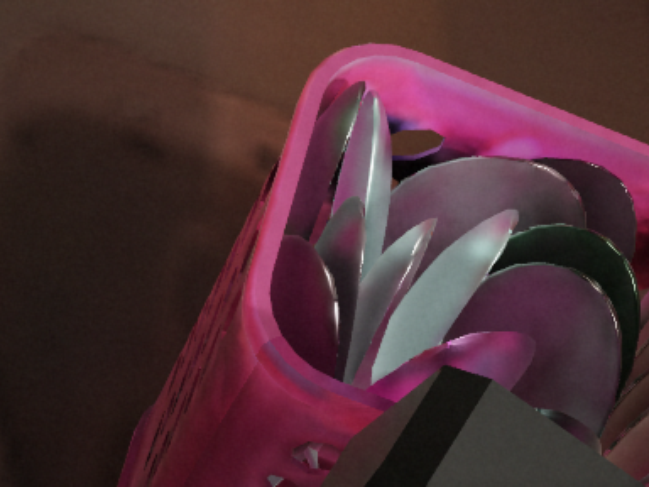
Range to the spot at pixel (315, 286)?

33.0 centimetres

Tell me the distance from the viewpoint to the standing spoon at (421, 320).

34.8 centimetres

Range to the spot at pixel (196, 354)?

40.1 centimetres

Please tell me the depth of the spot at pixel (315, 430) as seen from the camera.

33.7 centimetres

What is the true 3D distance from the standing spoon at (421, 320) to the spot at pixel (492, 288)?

2.1 centimetres

